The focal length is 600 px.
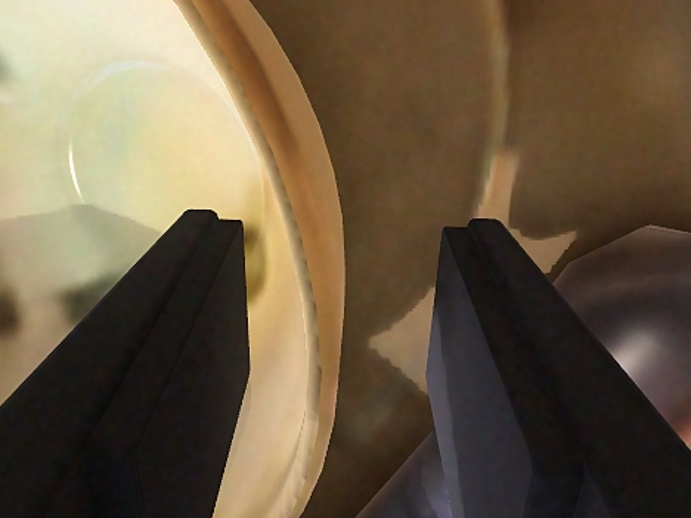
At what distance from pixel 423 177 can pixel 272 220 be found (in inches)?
1.13

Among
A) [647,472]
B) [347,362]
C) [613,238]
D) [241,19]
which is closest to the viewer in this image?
[647,472]

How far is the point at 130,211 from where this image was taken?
0.131m

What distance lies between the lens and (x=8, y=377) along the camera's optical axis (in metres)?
0.125

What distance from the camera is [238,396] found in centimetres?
7.1

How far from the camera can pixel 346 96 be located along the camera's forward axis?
0.357ft

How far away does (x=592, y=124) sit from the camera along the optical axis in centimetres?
9.7

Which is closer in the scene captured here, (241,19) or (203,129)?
(241,19)

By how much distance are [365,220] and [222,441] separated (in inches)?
2.50

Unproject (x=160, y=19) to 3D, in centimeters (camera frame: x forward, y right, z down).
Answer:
(9.9, -3.0, -3.9)

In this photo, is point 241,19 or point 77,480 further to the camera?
point 241,19

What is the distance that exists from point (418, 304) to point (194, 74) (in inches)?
2.40

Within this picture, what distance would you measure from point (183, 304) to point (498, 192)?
70 mm

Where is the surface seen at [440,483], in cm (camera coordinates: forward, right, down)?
(11.1, 1.8, 4.3)

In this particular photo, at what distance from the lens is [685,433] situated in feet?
0.297

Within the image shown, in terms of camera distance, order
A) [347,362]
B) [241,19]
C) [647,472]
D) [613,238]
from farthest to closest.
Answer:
[347,362], [613,238], [241,19], [647,472]

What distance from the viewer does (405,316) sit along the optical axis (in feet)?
0.399

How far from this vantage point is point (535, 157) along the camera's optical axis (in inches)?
4.00

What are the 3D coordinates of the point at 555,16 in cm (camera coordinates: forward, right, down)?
(9.3, 3.2, -3.7)

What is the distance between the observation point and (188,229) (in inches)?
2.58

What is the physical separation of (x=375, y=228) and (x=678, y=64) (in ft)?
0.182

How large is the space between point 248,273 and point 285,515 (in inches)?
2.27

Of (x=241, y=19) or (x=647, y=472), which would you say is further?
(x=241, y=19)
